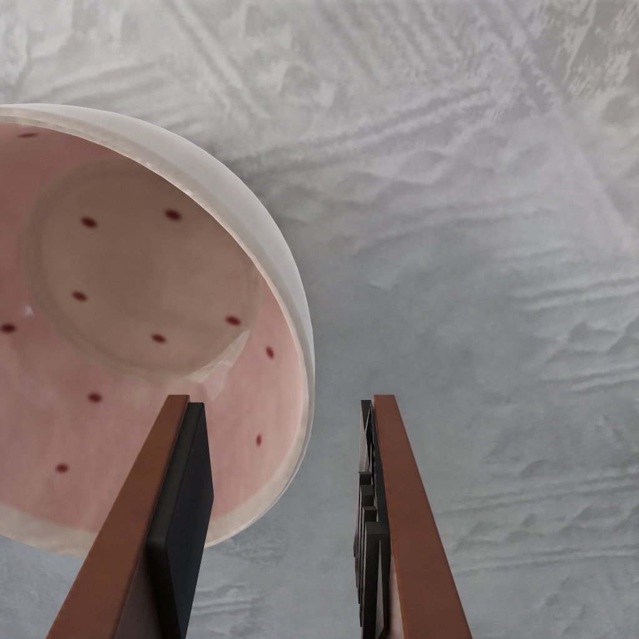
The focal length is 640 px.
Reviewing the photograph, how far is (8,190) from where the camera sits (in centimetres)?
17.8

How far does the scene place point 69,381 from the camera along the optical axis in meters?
0.207

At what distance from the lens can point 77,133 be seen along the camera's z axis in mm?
118

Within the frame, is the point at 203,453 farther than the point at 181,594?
Yes

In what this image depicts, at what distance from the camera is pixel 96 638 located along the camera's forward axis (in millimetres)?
78

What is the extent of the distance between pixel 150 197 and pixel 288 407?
0.235 ft

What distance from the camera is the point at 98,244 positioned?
0.191 metres

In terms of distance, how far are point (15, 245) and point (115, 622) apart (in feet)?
0.465

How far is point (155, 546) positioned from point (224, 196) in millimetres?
67

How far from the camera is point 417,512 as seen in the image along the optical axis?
0.318 feet

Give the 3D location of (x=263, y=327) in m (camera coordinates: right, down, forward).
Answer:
(-0.017, 0.003, 0.192)

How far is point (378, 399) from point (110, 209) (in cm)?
10.6

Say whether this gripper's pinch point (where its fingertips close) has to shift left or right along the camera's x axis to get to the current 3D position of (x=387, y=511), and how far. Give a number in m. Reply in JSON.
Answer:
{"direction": "right", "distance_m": 0.018}

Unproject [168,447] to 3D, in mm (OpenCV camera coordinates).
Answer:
(-26, 22, 110)

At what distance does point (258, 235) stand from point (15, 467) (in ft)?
0.371

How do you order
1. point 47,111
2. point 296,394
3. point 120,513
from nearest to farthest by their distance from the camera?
point 120,513, point 47,111, point 296,394

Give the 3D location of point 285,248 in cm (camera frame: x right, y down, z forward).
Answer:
(-0.8, -1.6, 14.8)

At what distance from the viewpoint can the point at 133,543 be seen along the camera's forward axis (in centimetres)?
9.2

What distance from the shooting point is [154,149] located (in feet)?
0.402

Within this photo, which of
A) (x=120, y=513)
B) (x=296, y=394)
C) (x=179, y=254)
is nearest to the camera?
(x=120, y=513)

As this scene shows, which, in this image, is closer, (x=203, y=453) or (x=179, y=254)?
(x=203, y=453)

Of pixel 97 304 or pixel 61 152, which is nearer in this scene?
pixel 61 152

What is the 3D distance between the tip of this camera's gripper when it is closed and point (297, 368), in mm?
40

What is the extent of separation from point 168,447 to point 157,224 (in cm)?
9.3

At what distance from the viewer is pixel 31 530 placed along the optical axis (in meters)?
0.177

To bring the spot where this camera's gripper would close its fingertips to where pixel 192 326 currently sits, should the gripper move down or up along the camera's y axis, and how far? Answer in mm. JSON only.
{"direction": "up", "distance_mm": 25}

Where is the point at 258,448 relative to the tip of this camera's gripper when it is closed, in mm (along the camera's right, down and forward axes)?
(-10, 9, 48)
